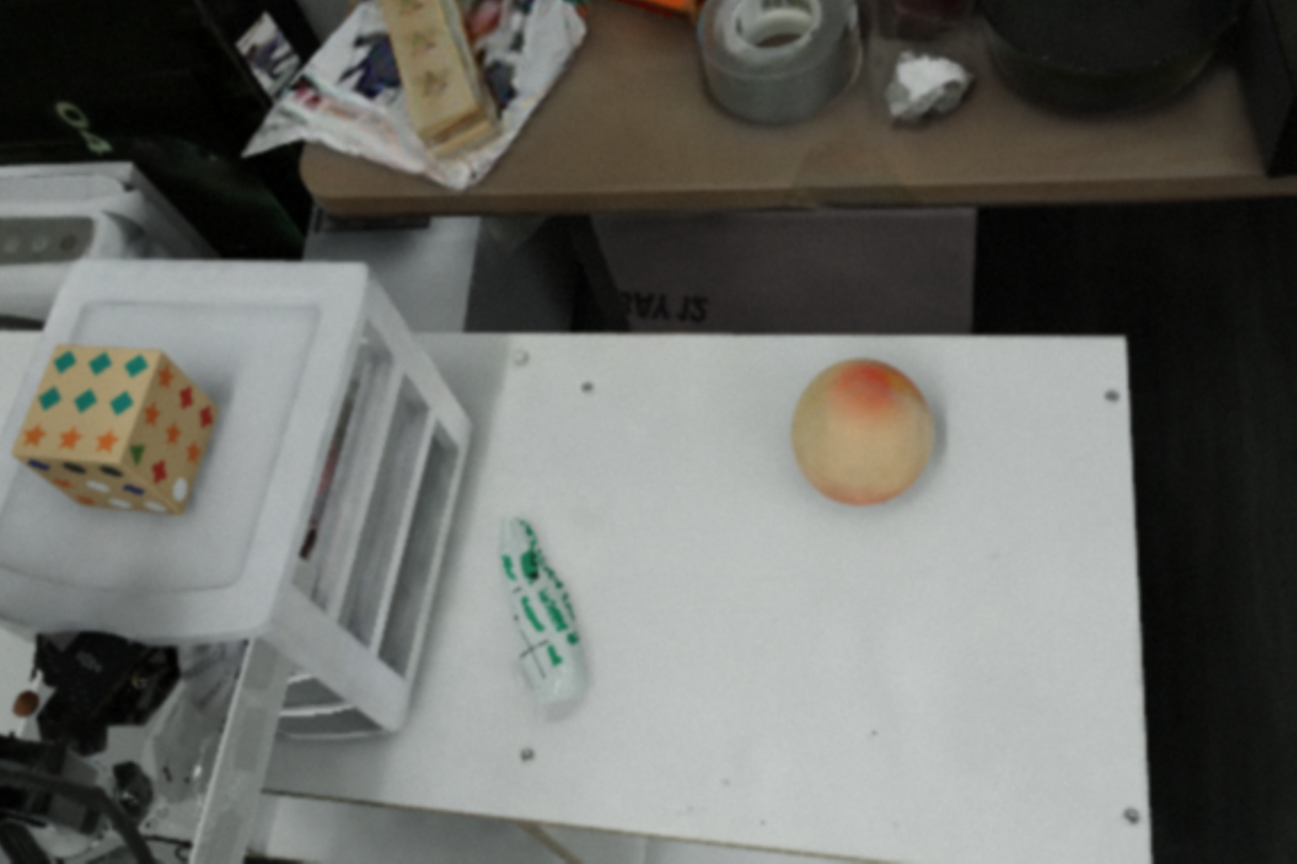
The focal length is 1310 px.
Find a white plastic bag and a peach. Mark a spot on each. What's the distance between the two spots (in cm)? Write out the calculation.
White plastic bag: at (564, 675), depth ≈ 69.2 cm
Peach: at (887, 422), depth ≈ 66.3 cm
Offset across the image ≈ 21.2 cm
Depth offset = 69.2 − 66.3 = 2.9 cm
Straight-line distance = √(offset across the image² + depth offset²) = √(21.2² + 2.9²) = 21.4 cm
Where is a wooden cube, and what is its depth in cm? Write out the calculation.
Location: (156, 420)
Opposite edges: (34, 397), (202, 455)
Apparent span = √((202 − 34)² + (455 − 397)²) = 178 px
Actual span ≈ 7.9 cm
Depth = focal length × actual span / apparent span = 1310 × 7.9 / 178 = 58.1 cm
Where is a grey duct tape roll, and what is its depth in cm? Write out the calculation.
Location: (792, 92)
Opposite edges: (702, 48), (859, 32)
Apparent span = √((859 − 702)² + (48 − 32)²) = 158 px
Actual span ≈ 11.1 cm
Depth = focal length × actual span / apparent span = 1310 × 11.1 / 158 = 92.0 cm
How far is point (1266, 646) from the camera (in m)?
1.433
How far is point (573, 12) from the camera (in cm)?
104.4
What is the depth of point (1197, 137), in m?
0.867
